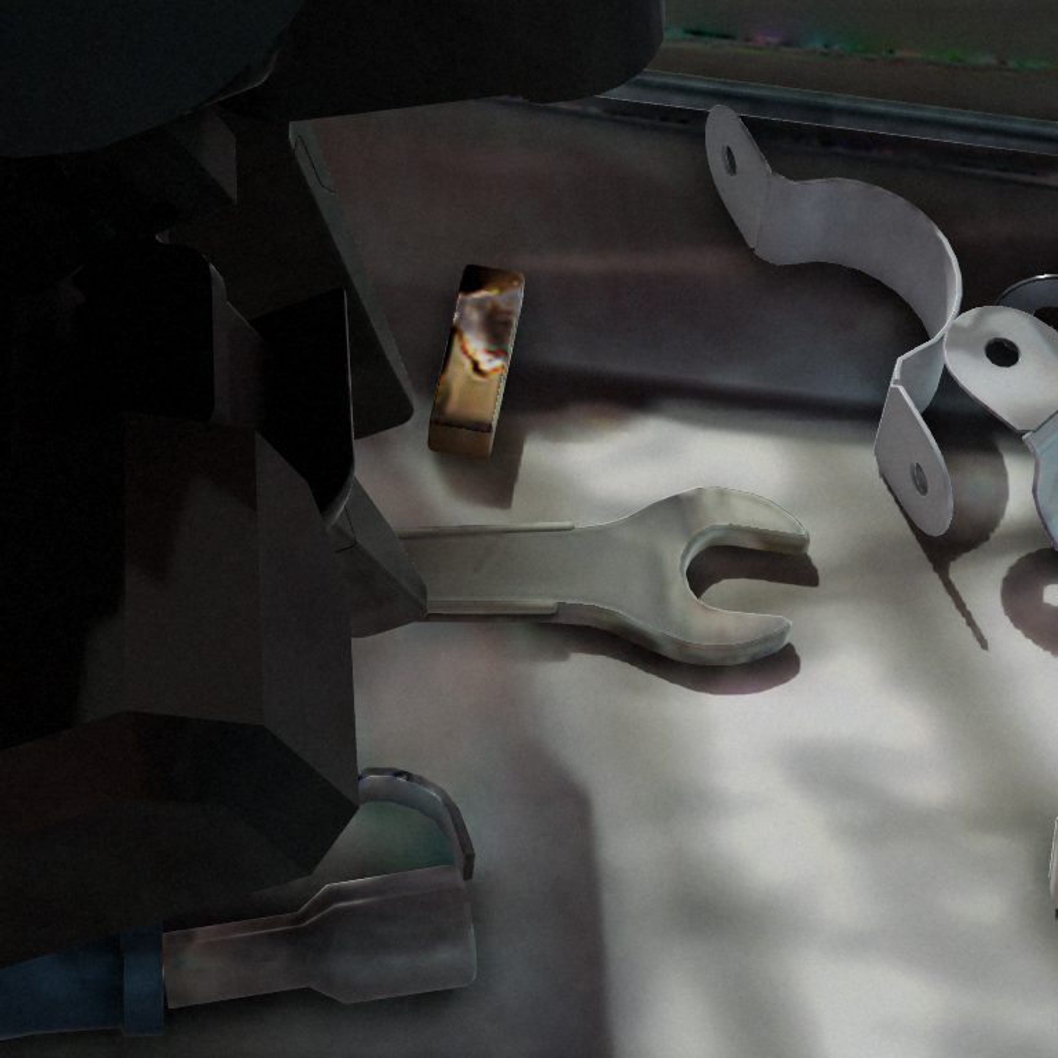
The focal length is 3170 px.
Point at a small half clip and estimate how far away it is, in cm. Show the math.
Pixel: (447, 818)
Edges: (363, 769), (475, 850)
Span in pixels = sqrt((475 - 363)^2 + (850 - 769)^2) = 138 px
Physical span: about 1.8 cm
Depth = focal length * physical span / span in pixels = 3170 * 1.8 / 138 = 41.3 cm
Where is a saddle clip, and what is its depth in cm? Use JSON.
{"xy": [860, 229], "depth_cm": 46.3}
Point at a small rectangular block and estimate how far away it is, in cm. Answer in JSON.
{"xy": [484, 303], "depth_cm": 45.3}
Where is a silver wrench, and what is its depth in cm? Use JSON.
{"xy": [630, 598], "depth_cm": 42.8}
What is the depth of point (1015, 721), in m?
0.425
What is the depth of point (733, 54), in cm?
49.6
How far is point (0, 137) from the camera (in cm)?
21.9
